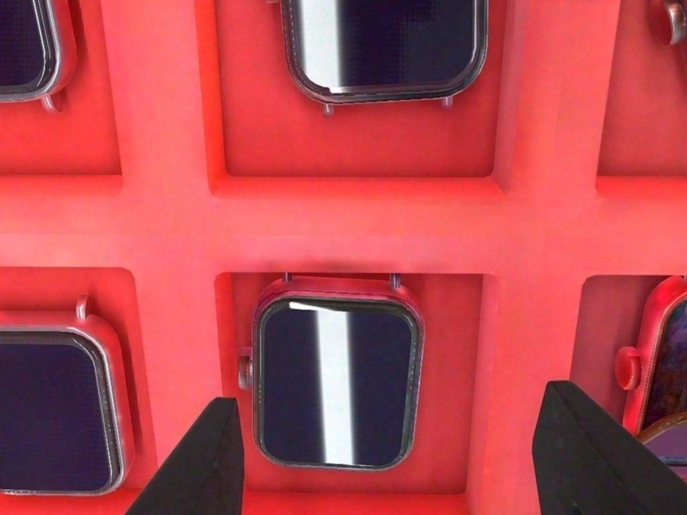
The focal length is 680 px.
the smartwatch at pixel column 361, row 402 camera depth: 144 mm
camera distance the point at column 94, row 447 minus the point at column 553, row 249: 21 mm
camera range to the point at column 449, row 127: 135 mm
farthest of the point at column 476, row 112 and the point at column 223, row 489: the point at column 476, row 112
